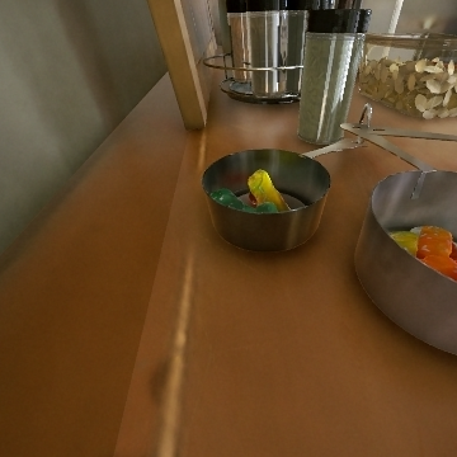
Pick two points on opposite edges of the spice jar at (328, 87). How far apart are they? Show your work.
True span ≈ 4.0 cm
Edge pixels: (302, 85), (352, 89)
Span in pixels = √((352 − 302)² + (89 − 85)²) = 50 px
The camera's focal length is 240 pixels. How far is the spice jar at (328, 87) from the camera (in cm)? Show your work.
Depth = focal length × true span / span in pixels = 240 × 4.0 / 50 = 19.2 cm
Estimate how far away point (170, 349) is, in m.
0.082
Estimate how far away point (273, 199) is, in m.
0.130
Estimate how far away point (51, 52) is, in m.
0.211
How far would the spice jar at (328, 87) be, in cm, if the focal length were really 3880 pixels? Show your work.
Depth = focal length × true span / span in pixels = 3880 × 4.0 / 50 = 310.4 cm
